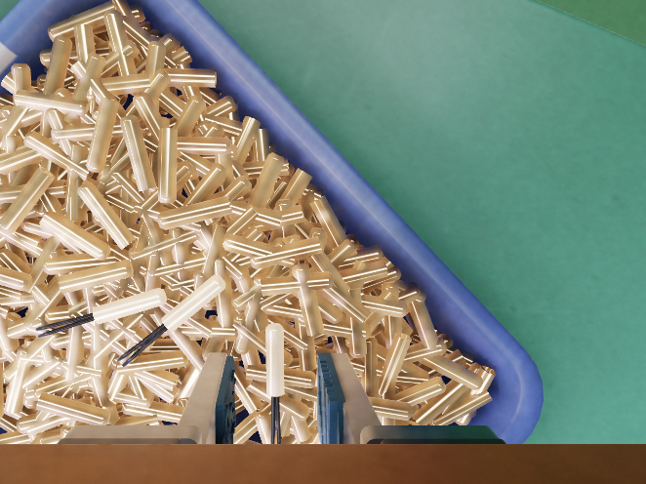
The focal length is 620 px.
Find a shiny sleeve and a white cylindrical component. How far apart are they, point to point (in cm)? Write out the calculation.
Shiny sleeve: pixel (44, 403), depth ≈ 20.1 cm
White cylindrical component: pixel (273, 339), depth ≈ 19.8 cm
Gap across the image ≈ 7.7 cm
Depth gap = 20.1 - 19.8 = 0.3 cm
Distance = √(gap across the image² + depth gap²) = √(7.7² + 0.3²) = 7.7 cm
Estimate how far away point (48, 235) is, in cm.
20.0
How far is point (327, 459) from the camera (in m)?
0.10
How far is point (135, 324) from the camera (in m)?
0.20
